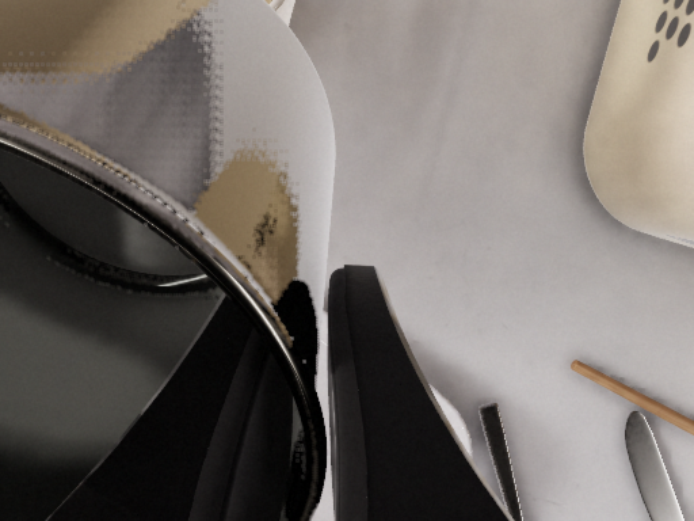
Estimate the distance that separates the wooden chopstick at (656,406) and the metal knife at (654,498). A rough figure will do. roughly 0.05 m
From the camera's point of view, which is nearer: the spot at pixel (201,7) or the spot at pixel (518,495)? the spot at pixel (201,7)
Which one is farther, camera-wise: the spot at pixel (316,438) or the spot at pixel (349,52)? the spot at pixel (349,52)
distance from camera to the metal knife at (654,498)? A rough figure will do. roughly 0.34 m
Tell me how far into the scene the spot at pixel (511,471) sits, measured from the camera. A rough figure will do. roughly 0.33 m
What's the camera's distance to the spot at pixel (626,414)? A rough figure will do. roughly 0.34 m
